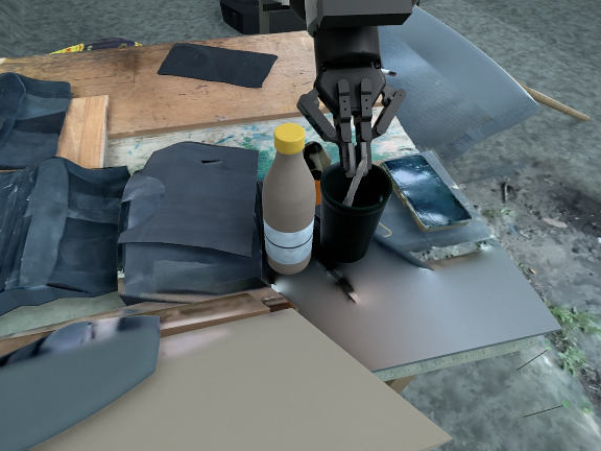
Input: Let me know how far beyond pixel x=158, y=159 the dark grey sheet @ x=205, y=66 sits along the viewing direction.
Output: Roughly 20.6 cm.
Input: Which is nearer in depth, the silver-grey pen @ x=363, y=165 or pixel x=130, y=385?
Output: That would be pixel x=130, y=385.
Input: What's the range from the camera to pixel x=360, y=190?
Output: 54.8 cm.
